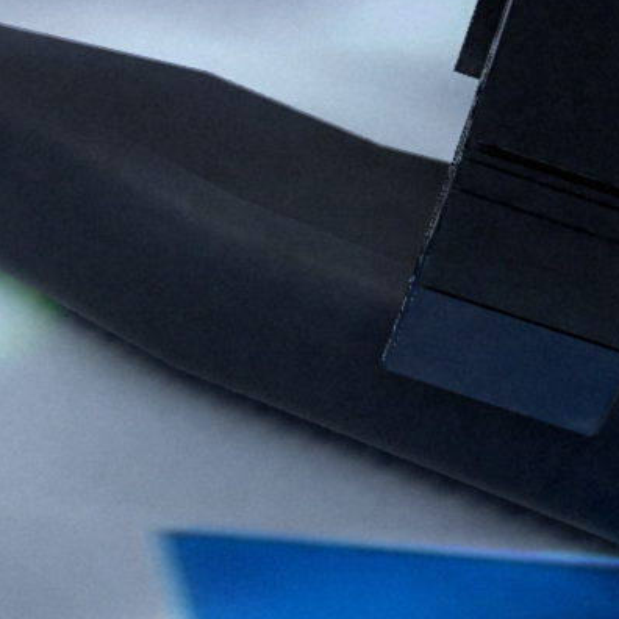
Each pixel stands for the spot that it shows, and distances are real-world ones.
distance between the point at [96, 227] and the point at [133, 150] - 1 centimetre.
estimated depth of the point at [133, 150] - 49 centimetres.
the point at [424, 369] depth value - 46 centimetres.
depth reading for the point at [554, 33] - 42 centimetres.
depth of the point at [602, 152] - 42 centimetres.
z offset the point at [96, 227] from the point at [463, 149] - 7 centimetres.
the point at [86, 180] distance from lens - 49 centimetres.
